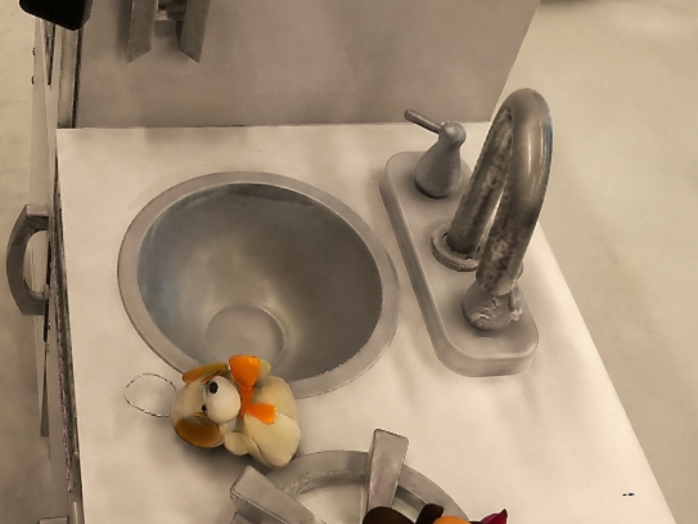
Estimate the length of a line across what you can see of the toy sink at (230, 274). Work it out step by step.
Actual size ≈ 16.7 cm
Edge pixels: (119, 249), (400, 312)
Size in the image = √((400 - 119)² + (312 - 249)²) = 288 px
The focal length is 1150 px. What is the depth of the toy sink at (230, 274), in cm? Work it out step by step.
Depth = focal length · actual size / size in the image = 1150 · 16.7 / 288 = 66.7 cm
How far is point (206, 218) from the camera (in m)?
0.723
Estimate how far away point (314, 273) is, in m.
0.728
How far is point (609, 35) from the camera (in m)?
1.618
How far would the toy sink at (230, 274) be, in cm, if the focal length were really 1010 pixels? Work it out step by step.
Depth = focal length · actual size / size in the image = 1010 · 16.7 / 288 = 58.6 cm
